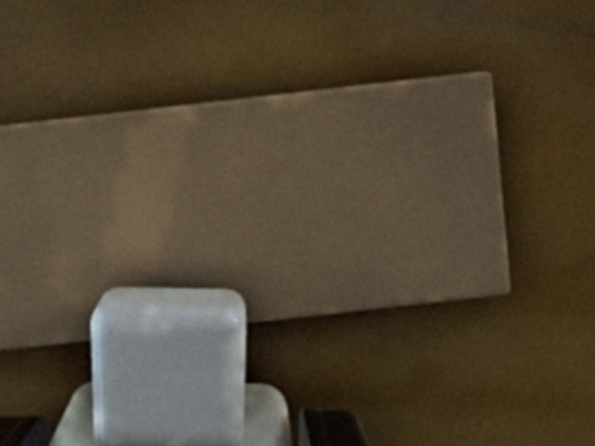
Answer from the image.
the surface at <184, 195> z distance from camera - 6.9cm
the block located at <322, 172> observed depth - 7.0cm
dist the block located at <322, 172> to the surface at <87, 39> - 3.6cm
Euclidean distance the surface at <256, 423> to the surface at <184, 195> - 2.6cm
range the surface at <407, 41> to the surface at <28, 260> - 5.3cm
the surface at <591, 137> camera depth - 8.8cm
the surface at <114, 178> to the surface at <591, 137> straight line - 6.0cm
